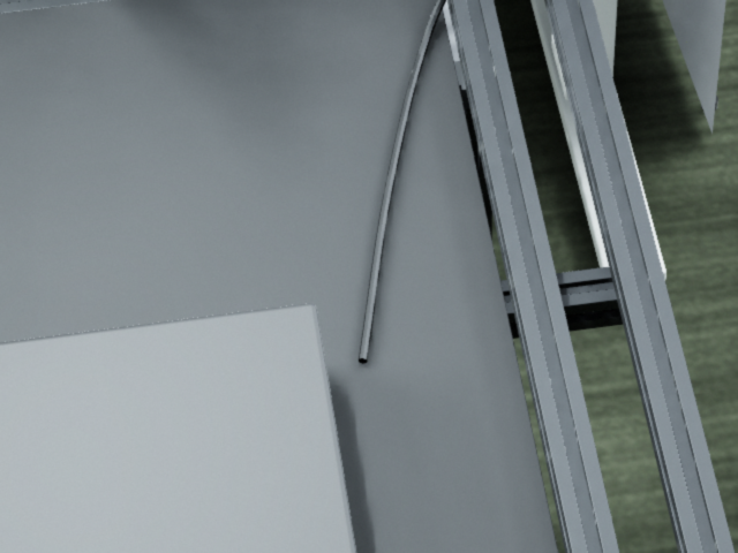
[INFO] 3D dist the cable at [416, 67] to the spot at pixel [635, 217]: 0.22m
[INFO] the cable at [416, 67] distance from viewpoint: 2.11m
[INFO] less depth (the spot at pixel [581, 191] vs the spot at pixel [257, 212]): the spot at pixel [257, 212]
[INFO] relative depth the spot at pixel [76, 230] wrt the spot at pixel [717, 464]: -0.75m
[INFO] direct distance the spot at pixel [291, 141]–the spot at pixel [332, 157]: 0.03m
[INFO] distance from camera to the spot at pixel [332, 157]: 2.07m
